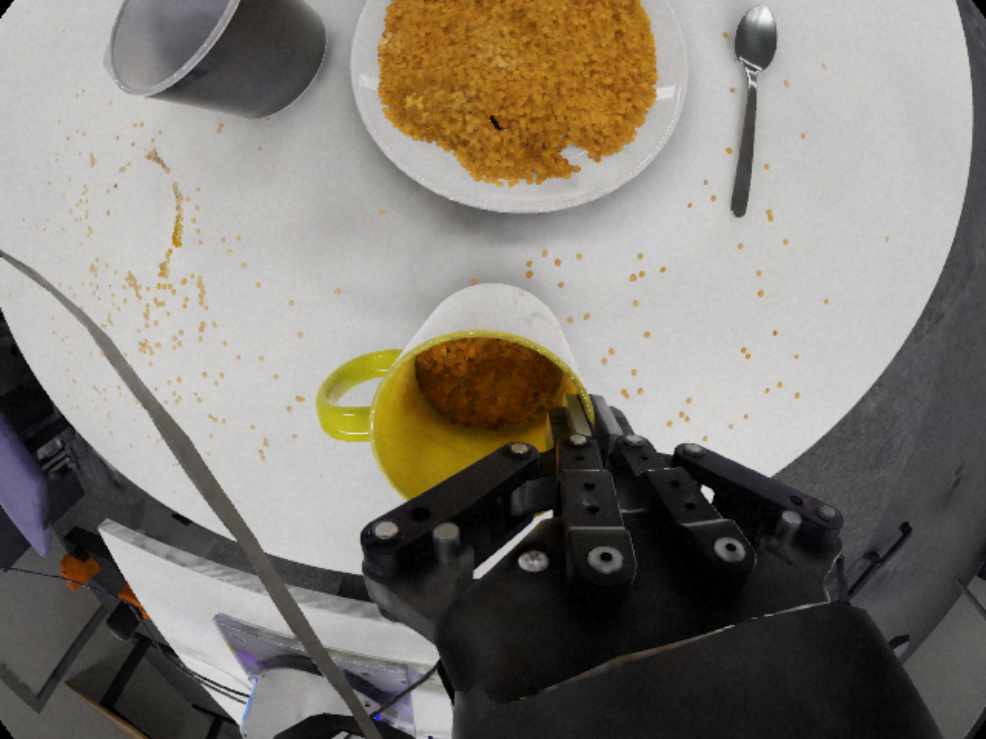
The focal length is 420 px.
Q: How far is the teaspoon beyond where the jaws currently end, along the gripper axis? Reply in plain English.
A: In the pointing direction, the distance still to close between the jaws and the teaspoon is 7.8 centimetres.
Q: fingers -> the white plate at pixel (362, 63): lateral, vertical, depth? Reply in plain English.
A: Your fingertips get to the white plate at pixel (362, 63) if you move the hand 10.9 centimetres left, 17.2 centimetres up and 7.0 centimetres forward.
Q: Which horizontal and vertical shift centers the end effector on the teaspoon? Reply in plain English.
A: Centering the claw on the teaspoon means moving it 12.5 centimetres right and 21.9 centimetres up.
